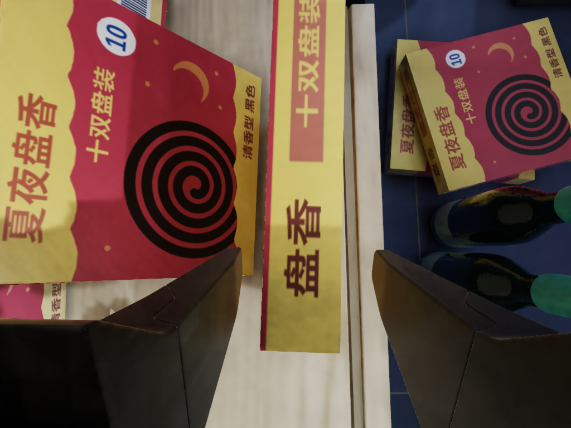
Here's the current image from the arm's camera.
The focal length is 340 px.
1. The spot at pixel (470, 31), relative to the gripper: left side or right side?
right
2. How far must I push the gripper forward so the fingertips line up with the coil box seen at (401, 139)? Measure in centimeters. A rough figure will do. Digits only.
23
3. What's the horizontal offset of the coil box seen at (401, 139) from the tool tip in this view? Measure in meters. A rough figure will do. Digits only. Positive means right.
0.10
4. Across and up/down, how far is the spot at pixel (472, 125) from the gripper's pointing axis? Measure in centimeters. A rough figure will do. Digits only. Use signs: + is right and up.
[16, 2]
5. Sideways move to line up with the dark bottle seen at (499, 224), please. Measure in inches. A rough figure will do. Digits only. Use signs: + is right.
5
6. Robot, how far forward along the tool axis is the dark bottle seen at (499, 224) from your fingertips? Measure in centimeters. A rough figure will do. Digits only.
11
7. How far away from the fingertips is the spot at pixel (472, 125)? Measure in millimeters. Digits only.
264
